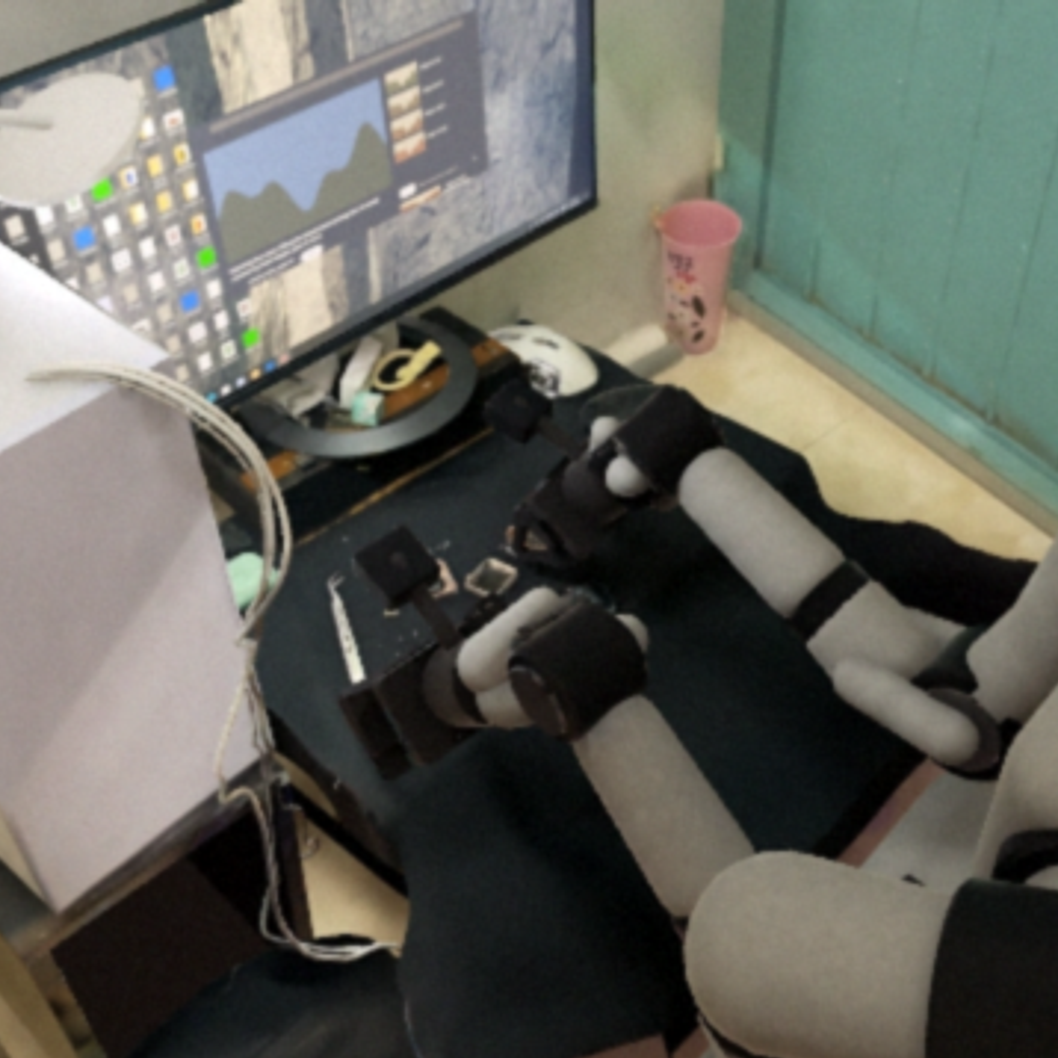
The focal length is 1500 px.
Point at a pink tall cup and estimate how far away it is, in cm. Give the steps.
Location: (710, 273)
Edge pixels: (695, 200), (695, 353)
Size in pixels = 353 - 200 = 153 px
Actual size: about 18.7 cm
Distance = focal length * actual size / size in pixels = 1500 * 18.7 / 153 = 183.3 cm
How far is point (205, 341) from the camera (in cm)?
115.8
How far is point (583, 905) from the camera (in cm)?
109.0
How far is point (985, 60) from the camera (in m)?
1.473
